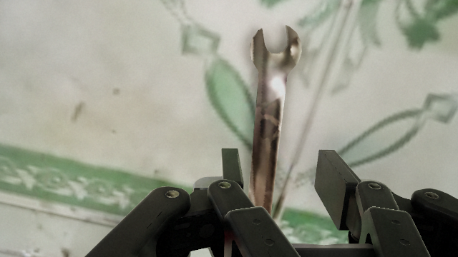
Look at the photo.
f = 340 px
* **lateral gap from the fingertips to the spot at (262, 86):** Left by 0.4 centimetres
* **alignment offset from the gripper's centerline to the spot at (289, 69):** Right by 1.0 centimetres / up by 4.4 centimetres
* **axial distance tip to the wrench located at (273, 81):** 2.8 centimetres
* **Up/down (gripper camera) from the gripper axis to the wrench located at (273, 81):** Up
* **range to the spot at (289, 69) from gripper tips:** 5.3 centimetres
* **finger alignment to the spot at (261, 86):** Left by 0.5 centimetres / up by 3.5 centimetres
